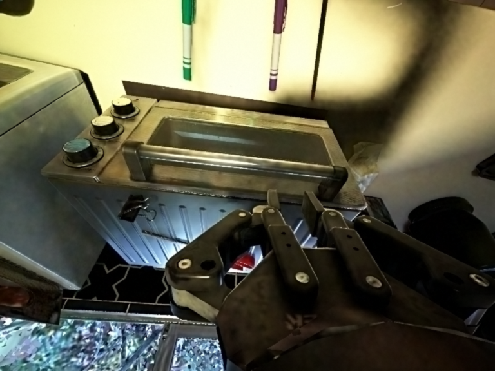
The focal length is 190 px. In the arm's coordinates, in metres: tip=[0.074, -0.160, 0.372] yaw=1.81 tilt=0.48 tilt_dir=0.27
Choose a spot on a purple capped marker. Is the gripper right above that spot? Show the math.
Purple capped marker: pixel (273, 78)
Where the gripper would land: (271, 76)
Offset right in the image ~ 0.005 m
Offset up in the image ~ -0.002 m
Image right, in the arm's axes = (cos(yaw), sin(yaw)) = (cos(1.81), sin(1.81)) = (-0.237, 0.972)
Image up, in the arm's axes = (-sin(yaw), cos(yaw)) = (-0.972, -0.237)
Move = offset right * image right + offset up * image up = 0.005 * (-0.237, 0.972) + (-0.002) * (-0.972, -0.237) = (0.001, 0.005) m
Goal = tip + move = (0.074, -0.160) + (0.001, 0.005) = (0.075, -0.155) m
Length of the move = sqrt(0.001**2 + 0.005**2) = 0.005 m
Lined up (within 0.02 m)? 0.005 < 0.02, so yes
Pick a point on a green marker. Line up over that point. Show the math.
Green marker: pixel (186, 26)
Where the gripper would land: (271, 76)
Offset right in the image ~ -0.144 m
Offset up in the image ~ 0.070 m
Image right, in the arm's axes = (cos(yaw), sin(yaw)) = (cos(1.81), sin(1.81)) = (-0.237, 0.972)
Image up, in the arm's axes = (-sin(yaw), cos(yaw)) = (-0.972, -0.237)
Move = offset right * image right + offset up * image up = -0.144 * (-0.237, 0.972) + 0.070 * (-0.972, -0.237) = (-0.034, -0.157) m
Goal = tip + move = (0.074, -0.160) + (-0.034, -0.157) = (0.040, -0.317) m
Length of the move = sqrt((-0.034)**2 + (-0.157)**2) = 0.161 m
Already lined up (within 0.02 m)? 0.161 >= 0.02, so no
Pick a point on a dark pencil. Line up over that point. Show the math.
Dark pencil: pixel (315, 78)
Where the gripper would land: (271, 76)
Offset right in the image ~ 0.084 m
Offset up in the image ~ -0.002 m
Image right, in the arm's axes = (cos(yaw), sin(yaw)) = (cos(1.81), sin(1.81)) = (-0.237, 0.972)
Image up, in the arm's axes = (-sin(yaw), cos(yaw)) = (-0.972, -0.237)
Move = offset right * image right + offset up * image up = 0.084 * (-0.237, 0.972) + (-0.002) * (-0.972, -0.237) = (-0.018, 0.082) m
Goal = tip + move = (0.074, -0.160) + (-0.018, 0.082) = (0.056, -0.078) m
Length of the move = sqrt((-0.018)**2 + 0.082**2) = 0.084 m
Already lined up (within 0.02 m)? 0.084 >= 0.02, so no
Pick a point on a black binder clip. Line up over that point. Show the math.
Black binder clip: pixel (131, 213)
Where the gripper would land: (271, 76)
Offset right in the image ~ -0.176 m
Offset up in the image ~ -0.065 m
Image right, in the arm's axes = (cos(yaw), sin(yaw)) = (cos(1.81), sin(1.81)) = (-0.237, 0.972)
Image up, in the arm's axes = (-sin(yaw), cos(yaw)) = (-0.972, -0.237)
Move = offset right * image right + offset up * image up = -0.176 * (-0.237, 0.972) + (-0.065) * (-0.972, -0.237) = (0.105, -0.156) m
Goal = tip + move = (0.074, -0.160) + (0.105, -0.156) = (0.179, -0.316) m
Length of the move = sqrt(0.105**2 + (-0.156)**2) = 0.188 m
Already lined up (within 0.02 m)? 0.188 >= 0.02, so no
